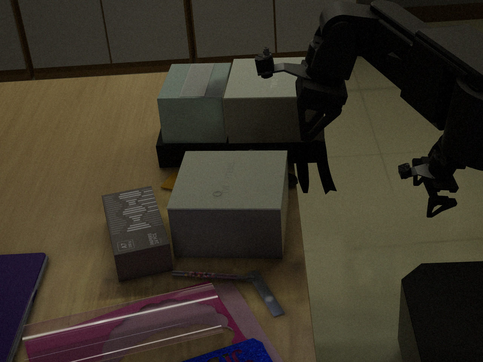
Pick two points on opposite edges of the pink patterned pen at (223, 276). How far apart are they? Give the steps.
True span ~ 14.1 cm
Endpoints: (171, 273), (255, 278)
Apparent span = sqrt((255 - 171)**2 + (278 - 273)**2) = 84 px
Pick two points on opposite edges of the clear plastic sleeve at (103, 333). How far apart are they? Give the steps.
True span ~ 28.5 cm
Endpoints: (23, 352), (221, 307)
Apparent span = sqrt((221 - 23)**2 + (352 - 307)**2) = 203 px
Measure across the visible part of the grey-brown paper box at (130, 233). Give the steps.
True span ~ 9.3 cm
Endpoints: (110, 238), (164, 227)
Apparent span = sqrt((164 - 110)**2 + (238 - 227)**2) = 55 px
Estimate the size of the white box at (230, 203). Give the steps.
True span ~ 21.1 cm
Endpoints: (168, 202), (287, 204)
Apparent span = sqrt((287 - 168)**2 + (204 - 202)**2) = 119 px
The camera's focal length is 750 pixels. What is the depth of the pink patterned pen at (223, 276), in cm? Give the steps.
Distance = focal length * true span / apparent span = 750 * 14.1 / 84 = 125.9 cm
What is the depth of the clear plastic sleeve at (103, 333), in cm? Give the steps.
Distance = focal length * true span / apparent span = 750 * 28.5 / 203 = 105.3 cm
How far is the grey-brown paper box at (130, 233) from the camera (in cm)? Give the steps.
Distance = focal length * true span / apparent span = 750 * 9.3 / 55 = 126.8 cm
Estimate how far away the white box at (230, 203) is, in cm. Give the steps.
Distance = focal length * true span / apparent span = 750 * 21.1 / 119 = 133.0 cm
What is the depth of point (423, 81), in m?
0.907
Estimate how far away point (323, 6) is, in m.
3.562
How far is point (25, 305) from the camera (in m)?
1.192
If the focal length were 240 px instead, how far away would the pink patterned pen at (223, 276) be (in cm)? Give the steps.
Distance = focal length * true span / apparent span = 240 * 14.1 / 84 = 40.3 cm
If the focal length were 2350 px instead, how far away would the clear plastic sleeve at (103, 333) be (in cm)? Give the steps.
Distance = focal length * true span / apparent span = 2350 * 28.5 / 203 = 329.9 cm
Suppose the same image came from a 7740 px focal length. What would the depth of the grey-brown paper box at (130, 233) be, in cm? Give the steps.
Distance = focal length * true span / apparent span = 7740 * 9.3 / 55 = 1308.8 cm
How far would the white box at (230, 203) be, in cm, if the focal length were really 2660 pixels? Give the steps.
Distance = focal length * true span / apparent span = 2660 * 21.1 / 119 = 471.6 cm
